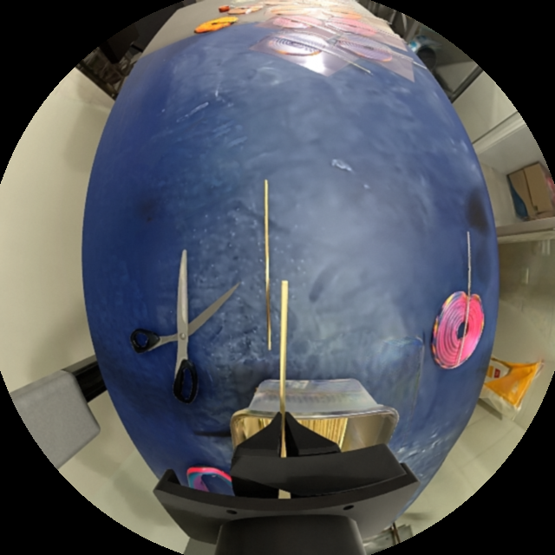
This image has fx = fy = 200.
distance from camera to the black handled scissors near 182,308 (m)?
Estimated at 0.266m.
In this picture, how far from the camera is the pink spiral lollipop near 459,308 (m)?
It's 0.239m away.
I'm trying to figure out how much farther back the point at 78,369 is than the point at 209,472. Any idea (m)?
Estimated 0.050m.
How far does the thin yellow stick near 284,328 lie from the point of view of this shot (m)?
Approximately 0.121m.
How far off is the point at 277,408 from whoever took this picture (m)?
Close to 0.192m.
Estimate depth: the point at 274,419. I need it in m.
About 0.112m.
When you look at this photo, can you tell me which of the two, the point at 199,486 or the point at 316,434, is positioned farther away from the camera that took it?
That would be the point at 199,486.
